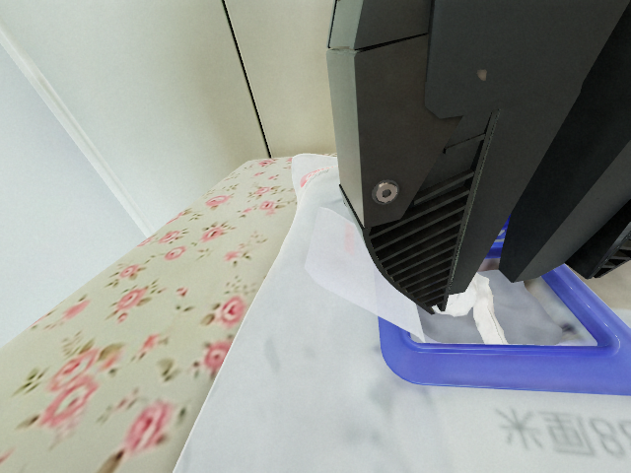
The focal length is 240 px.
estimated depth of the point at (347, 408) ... 2.9 inches
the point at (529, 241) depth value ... 3.0 inches
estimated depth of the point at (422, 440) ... 2.4 inches
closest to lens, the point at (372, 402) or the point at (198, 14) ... the point at (372, 402)
